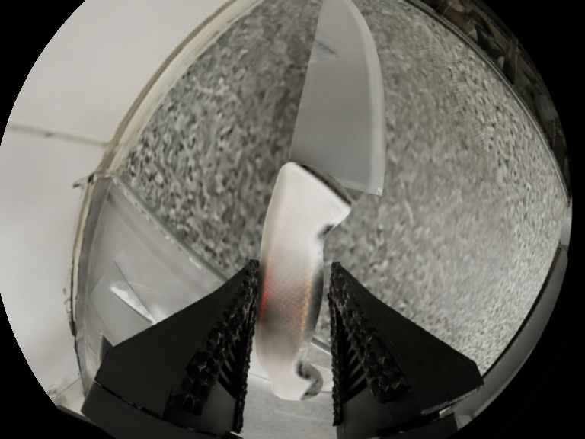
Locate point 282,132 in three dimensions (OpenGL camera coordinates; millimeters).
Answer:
(-7, 68, -152)

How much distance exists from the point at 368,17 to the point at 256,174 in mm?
211

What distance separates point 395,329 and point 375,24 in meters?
0.257

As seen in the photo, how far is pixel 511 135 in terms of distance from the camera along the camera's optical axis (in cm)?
13.0

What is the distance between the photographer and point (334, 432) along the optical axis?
0.572ft

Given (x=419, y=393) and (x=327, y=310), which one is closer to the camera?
(x=419, y=393)

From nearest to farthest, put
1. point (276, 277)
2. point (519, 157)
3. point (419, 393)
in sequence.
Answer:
1. point (419, 393)
2. point (276, 277)
3. point (519, 157)

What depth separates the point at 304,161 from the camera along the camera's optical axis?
94 mm

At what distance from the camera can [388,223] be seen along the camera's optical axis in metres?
0.151

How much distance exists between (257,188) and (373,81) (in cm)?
11.1

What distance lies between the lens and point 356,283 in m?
0.072

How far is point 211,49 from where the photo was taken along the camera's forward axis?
151mm

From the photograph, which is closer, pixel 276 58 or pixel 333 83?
pixel 333 83

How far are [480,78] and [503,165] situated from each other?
0.107 metres

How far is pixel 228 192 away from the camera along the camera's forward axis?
15.9 cm

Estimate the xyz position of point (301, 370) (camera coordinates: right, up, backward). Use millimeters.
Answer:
(5, -81, -91)

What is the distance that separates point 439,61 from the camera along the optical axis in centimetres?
13.3
